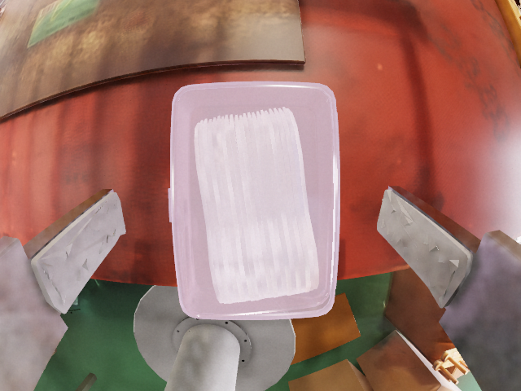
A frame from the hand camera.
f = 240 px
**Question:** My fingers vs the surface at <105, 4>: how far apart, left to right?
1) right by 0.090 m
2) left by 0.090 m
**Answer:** 2

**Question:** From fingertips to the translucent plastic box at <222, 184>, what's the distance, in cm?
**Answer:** 1.4 cm

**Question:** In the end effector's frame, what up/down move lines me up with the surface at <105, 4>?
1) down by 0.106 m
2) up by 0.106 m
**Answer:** 2

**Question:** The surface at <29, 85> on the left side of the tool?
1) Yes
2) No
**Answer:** 1

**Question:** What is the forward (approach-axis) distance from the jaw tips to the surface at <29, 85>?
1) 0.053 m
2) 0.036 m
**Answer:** 1

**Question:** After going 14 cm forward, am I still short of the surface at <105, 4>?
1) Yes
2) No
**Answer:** 2

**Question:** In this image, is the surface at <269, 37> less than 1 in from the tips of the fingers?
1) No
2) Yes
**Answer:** 1

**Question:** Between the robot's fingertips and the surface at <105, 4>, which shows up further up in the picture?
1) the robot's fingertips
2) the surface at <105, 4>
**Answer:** 2

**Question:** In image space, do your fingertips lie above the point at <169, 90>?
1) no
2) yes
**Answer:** 1

